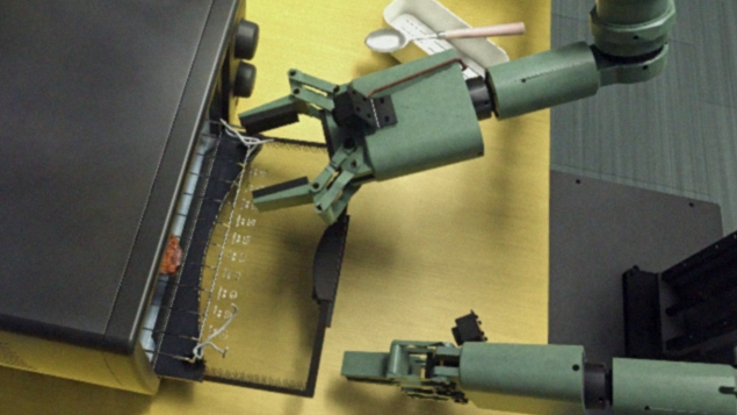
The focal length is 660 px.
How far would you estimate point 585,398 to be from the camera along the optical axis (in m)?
0.519

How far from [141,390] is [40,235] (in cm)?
16.3

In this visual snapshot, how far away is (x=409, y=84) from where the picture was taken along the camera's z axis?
0.558 metres

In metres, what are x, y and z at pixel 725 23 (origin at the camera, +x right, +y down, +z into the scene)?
(1.079, -0.554, 2.048)

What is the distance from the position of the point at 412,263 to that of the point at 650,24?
325 mm

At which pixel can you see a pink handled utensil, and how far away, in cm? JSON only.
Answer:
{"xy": [388, 43], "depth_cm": 76.8}

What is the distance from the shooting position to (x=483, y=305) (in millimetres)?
701

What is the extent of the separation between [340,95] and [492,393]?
266 millimetres

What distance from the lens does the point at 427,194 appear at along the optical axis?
74.6cm

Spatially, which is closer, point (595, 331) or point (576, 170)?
point (595, 331)

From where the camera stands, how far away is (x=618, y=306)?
117.0 cm

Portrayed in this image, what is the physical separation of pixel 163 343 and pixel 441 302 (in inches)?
11.22

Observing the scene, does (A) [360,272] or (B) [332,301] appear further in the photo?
(A) [360,272]

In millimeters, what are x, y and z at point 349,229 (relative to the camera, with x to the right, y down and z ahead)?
(-20, 24, 710)

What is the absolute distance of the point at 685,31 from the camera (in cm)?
200.3

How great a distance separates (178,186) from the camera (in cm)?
48.5

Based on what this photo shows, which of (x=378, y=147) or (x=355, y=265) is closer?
(x=378, y=147)

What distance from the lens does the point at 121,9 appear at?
1.766ft
